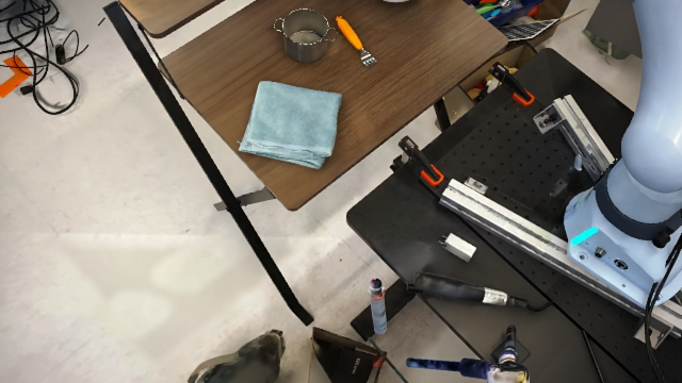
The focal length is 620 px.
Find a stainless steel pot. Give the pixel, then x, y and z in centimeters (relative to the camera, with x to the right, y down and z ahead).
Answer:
[312,27], at (-6.1, -35.6, 134.9)

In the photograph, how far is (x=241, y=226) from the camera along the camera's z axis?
60.46 inches

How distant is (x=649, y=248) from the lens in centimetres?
97.0

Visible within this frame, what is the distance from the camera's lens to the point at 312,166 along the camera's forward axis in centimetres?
121.6

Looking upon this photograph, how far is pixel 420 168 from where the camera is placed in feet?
3.911

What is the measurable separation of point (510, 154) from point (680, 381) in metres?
0.480

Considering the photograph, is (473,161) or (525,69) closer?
(473,161)

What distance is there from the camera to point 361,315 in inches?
68.63

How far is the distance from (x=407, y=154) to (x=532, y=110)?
280 mm

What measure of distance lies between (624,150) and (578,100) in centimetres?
53.7

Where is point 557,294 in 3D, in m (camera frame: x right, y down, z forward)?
(0.375, 0.178, 1.081)

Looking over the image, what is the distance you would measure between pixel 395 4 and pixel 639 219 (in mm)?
736

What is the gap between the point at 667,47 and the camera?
2.388ft

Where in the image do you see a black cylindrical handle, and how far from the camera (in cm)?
[447, 287], 105.5 cm

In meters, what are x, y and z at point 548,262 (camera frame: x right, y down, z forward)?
(0.362, 0.124, 1.091)

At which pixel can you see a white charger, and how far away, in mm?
(455, 244), 1098 mm

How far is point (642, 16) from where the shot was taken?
0.744 m

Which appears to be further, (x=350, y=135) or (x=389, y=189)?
(x=350, y=135)

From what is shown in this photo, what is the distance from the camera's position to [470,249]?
1094mm

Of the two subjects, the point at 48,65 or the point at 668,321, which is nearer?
the point at 668,321

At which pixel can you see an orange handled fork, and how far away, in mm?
(356,40), 1334 mm

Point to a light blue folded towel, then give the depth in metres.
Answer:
[309,127], 1.234 metres
